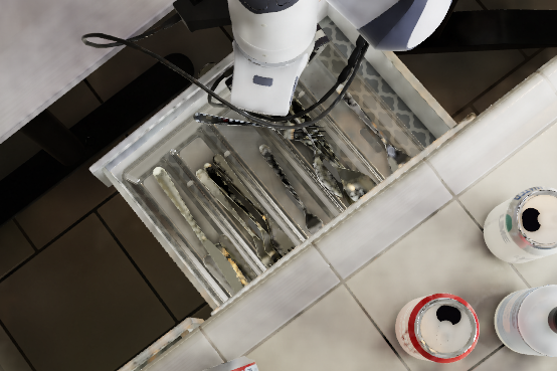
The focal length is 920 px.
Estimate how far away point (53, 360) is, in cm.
193.5
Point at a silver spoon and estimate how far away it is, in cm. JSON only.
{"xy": [359, 185], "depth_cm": 120.6}
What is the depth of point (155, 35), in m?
1.99
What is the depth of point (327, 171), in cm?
121.7
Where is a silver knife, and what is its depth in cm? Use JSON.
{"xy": [236, 287], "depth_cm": 121.3}
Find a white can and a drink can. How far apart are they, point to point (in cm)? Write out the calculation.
White can: at (537, 219), depth: about 85.3 cm
Drink can: at (439, 323), depth: about 85.2 cm
Offset in the image plane: about 13.3 cm
Depth offset = 85.3 - 85.2 = 0.1 cm
Total distance = sqrt(offset in the image plane^2 + depth offset^2) = sqrt(13.3^2 + 0.1^2) = 13.3 cm
